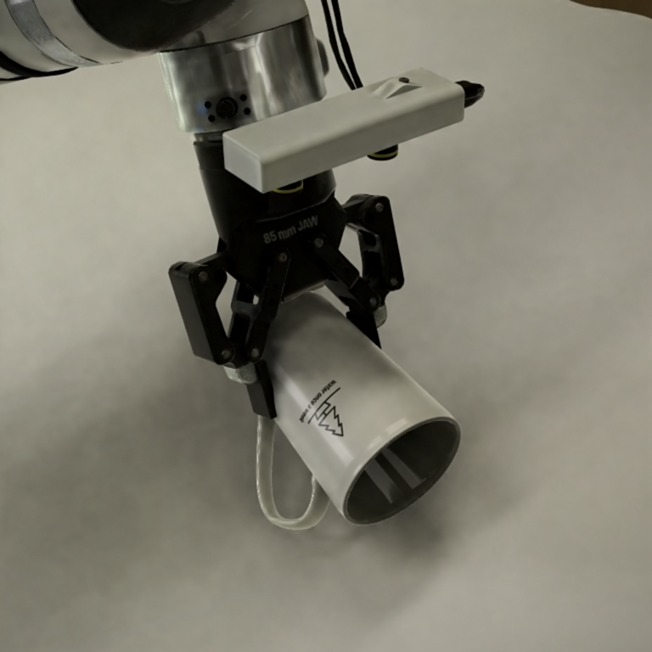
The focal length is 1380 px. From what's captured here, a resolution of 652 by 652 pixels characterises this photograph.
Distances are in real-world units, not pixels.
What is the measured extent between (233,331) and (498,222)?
25.1cm

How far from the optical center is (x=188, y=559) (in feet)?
2.751

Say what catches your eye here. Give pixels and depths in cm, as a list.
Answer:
- white cup [344, 437]: 76.6 cm

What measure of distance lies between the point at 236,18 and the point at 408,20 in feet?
1.320

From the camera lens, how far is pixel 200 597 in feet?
2.700

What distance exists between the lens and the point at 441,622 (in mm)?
799

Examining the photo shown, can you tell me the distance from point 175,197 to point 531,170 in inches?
10.24

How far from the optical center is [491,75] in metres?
1.060

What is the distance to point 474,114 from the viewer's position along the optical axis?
3.402 ft

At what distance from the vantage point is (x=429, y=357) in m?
0.910

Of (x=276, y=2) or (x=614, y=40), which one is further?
(x=614, y=40)

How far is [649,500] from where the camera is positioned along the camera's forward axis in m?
0.834

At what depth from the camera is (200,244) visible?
986mm

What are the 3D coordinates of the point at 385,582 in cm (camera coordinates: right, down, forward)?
(3.5, 15.2, 81.8)

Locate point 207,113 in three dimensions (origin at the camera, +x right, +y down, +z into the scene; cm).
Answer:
(-6.4, -11.5, 74.7)

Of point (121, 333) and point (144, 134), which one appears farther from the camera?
point (144, 134)

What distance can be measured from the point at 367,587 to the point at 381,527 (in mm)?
41

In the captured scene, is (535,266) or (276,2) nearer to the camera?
(276,2)
